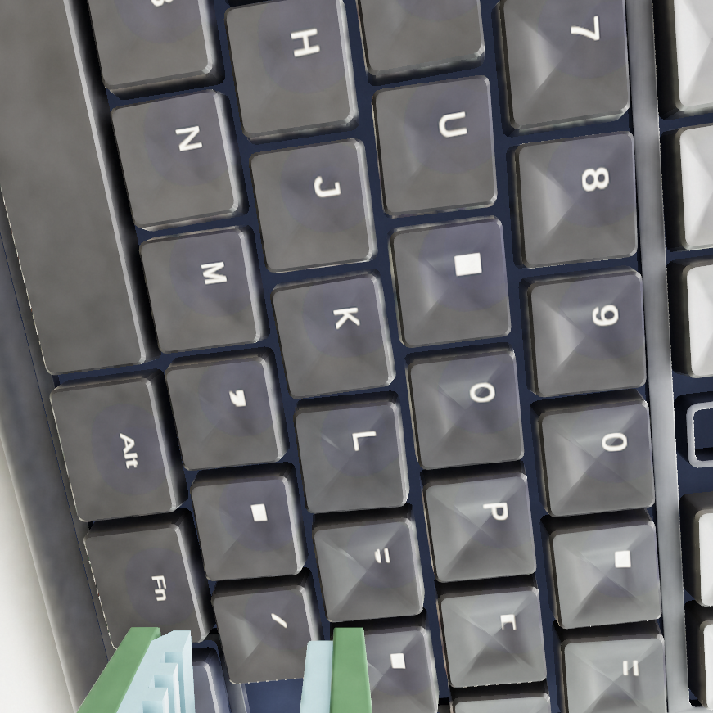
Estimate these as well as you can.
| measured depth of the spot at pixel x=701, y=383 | 11.0 centimeters |
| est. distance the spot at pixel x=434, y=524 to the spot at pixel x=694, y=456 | 4.3 centimeters |
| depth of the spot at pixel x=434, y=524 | 10.6 centimeters |
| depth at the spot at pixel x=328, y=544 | 10.8 centimeters |
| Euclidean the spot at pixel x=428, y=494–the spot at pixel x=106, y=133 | 7.3 centimeters |
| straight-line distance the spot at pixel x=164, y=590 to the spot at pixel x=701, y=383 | 9.5 centimeters |
